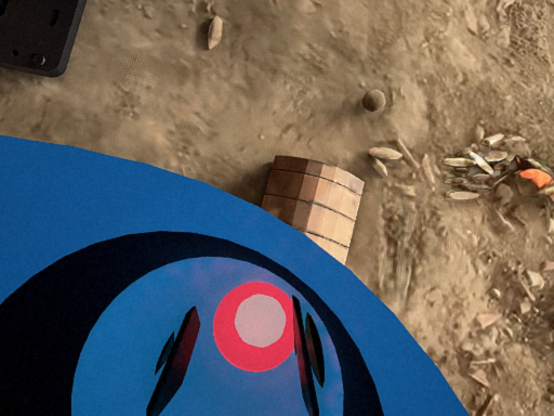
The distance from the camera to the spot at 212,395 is 0.079 m.
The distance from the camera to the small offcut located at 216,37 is 0.317 m.
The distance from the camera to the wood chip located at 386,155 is 0.315 m.
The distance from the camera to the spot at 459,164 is 0.321 m.
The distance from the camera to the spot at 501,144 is 0.326 m.
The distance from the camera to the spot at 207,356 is 0.090 m.
